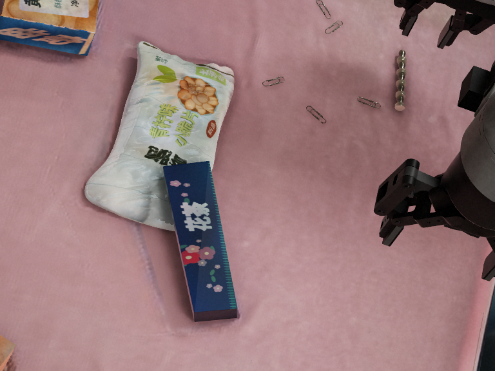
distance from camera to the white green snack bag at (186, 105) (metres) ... 1.84
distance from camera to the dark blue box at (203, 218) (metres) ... 1.76
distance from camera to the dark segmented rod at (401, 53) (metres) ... 1.99
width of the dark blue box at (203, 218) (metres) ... 0.05
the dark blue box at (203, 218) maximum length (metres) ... 0.17
